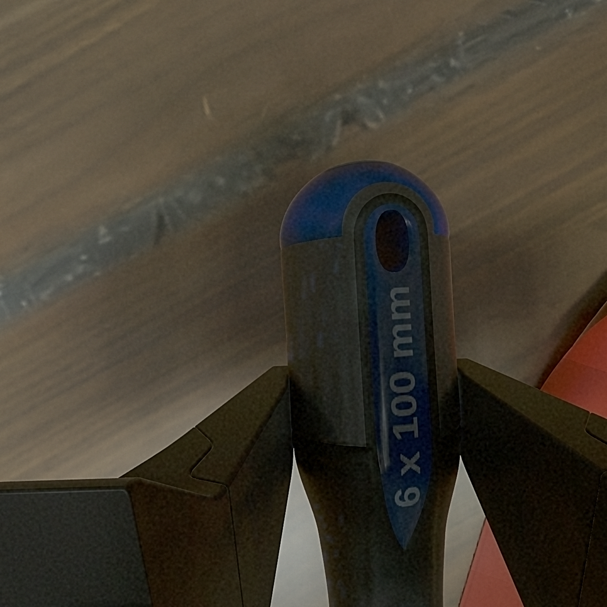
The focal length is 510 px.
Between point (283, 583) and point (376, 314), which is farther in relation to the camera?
point (283, 583)

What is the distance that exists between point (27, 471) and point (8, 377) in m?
0.036

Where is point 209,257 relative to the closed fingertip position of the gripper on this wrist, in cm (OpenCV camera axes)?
(-4.8, -3.5, 8.2)

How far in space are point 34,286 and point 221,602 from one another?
6.75 inches

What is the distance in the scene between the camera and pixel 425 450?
0.088 metres

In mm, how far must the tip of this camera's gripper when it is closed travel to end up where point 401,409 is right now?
24

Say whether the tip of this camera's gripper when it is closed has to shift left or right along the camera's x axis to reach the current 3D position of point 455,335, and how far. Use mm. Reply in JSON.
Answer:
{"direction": "right", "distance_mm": 44}

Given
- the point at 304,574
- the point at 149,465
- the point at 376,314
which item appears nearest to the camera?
the point at 149,465

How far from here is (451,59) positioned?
0.642 ft

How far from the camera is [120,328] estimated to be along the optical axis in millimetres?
193

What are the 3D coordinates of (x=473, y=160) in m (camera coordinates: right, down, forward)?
(0.064, -0.054, 0.193)

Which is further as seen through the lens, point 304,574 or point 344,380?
point 304,574

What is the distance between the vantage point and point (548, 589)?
2.82 inches

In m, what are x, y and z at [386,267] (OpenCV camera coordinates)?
(0.016, -0.007, 0.100)

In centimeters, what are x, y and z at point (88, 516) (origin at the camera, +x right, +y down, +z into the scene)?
(-1.6, 1.6, 3.7)

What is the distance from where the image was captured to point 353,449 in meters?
0.088

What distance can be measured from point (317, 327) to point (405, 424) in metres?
0.023

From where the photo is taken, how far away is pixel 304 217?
0.305ft

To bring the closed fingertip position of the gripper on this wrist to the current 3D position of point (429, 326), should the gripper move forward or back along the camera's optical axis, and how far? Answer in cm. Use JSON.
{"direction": "back", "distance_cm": 2.2}

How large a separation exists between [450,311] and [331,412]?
2.9cm

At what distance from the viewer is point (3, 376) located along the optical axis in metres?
0.194

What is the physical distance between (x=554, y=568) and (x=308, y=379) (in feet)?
0.153

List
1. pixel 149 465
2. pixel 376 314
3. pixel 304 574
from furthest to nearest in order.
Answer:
pixel 304 574, pixel 376 314, pixel 149 465

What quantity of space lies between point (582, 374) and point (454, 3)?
14.9 centimetres

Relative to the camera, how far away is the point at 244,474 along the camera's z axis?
0.067 meters

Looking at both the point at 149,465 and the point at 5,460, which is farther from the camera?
the point at 5,460

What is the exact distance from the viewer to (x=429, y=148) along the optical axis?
0.637 feet
